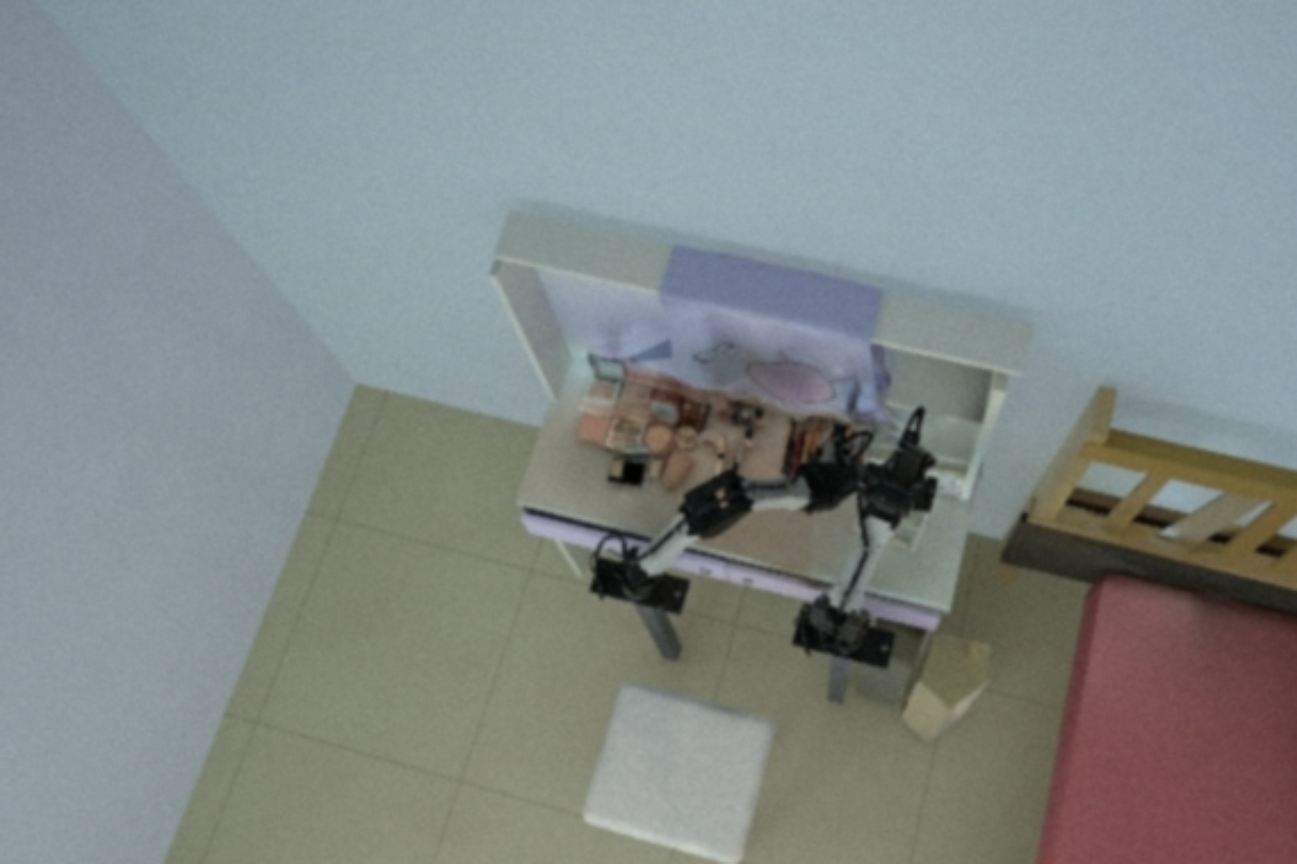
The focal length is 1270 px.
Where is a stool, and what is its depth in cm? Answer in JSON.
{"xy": [659, 789], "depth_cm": 291.5}
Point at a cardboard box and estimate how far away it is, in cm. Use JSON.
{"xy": [953, 673], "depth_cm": 286.1}
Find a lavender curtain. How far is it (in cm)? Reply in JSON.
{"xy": [741, 306], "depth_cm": 231.0}
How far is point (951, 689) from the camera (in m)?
2.849
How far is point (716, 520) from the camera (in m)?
2.456
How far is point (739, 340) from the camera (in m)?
2.612
